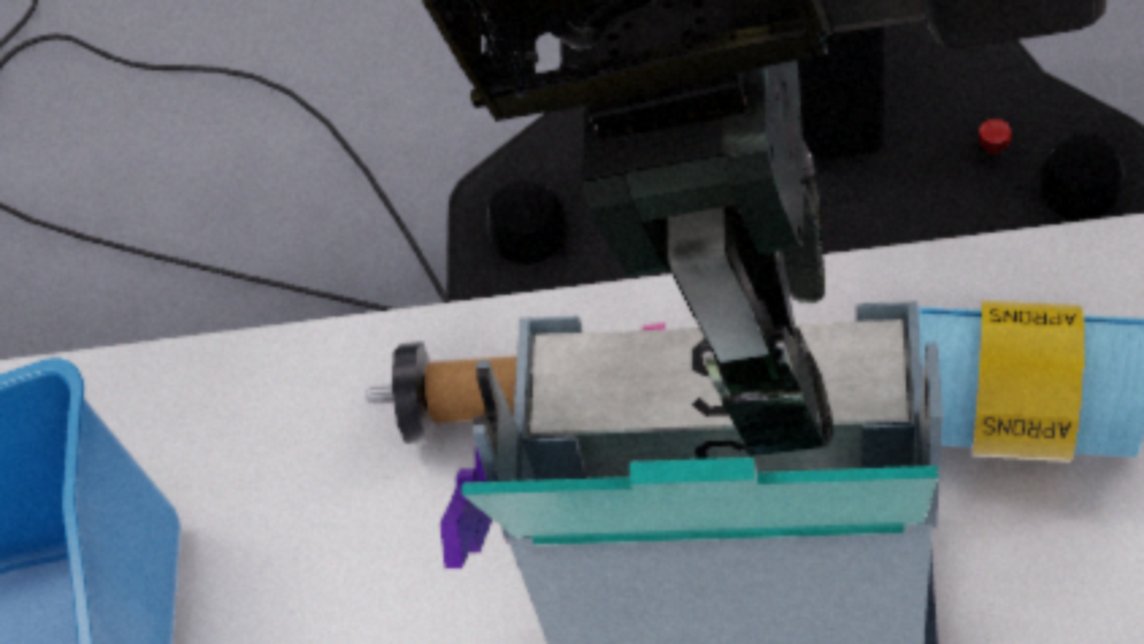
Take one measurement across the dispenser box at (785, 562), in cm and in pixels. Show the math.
True span ≈ 15.1 cm
Edges: (519, 569), (932, 559)
Apparent span = √((932 − 519)² + (569 − 559)²) = 413 px
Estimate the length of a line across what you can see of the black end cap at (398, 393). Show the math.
True span ≈ 4.3 cm
Edges: (395, 349), (402, 435)
Apparent span = √((402 − 395)² + (435 − 349)²) = 86 px
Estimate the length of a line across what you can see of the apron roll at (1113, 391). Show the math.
True span ≈ 6.7 cm
Edges: (1108, 456), (1120, 316)
Apparent span = √((1120 − 1108)² + (456 − 316)²) = 141 px
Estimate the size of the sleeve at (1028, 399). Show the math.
True span ≈ 7.5 cm
Edges: (1024, 459), (1035, 303)
Apparent span = √((1035 − 1024)² + (459 − 303)²) = 156 px
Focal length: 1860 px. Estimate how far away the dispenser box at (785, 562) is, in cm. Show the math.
Distance = focal length × true span ÷ apparent span = 1860 × 15.1 ÷ 413 = 68.0 cm
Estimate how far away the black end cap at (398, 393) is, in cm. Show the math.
Distance = focal length × true span ÷ apparent span = 1860 × 4.3 ÷ 86 = 93.0 cm
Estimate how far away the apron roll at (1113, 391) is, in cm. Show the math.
Distance = focal length × true span ÷ apparent span = 1860 × 6.7 ÷ 141 = 88.4 cm
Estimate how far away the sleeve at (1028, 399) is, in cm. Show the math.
Distance = focal length × true span ÷ apparent span = 1860 × 7.5 ÷ 156 = 89.4 cm
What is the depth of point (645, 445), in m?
0.69
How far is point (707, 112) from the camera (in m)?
0.52
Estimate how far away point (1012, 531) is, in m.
0.91
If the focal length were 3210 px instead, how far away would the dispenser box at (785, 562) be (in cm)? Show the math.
Distance = focal length × true span ÷ apparent span = 3210 × 15.1 ÷ 413 = 117.4 cm
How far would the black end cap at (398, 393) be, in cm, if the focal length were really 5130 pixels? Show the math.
Distance = focal length × true span ÷ apparent span = 5130 × 4.3 ÷ 86 = 256.5 cm
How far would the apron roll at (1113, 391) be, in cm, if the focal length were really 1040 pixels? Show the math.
Distance = focal length × true span ÷ apparent span = 1040 × 6.7 ÷ 141 = 49.4 cm
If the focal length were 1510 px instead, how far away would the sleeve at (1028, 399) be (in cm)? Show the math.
Distance = focal length × true span ÷ apparent span = 1510 × 7.5 ÷ 156 = 72.6 cm
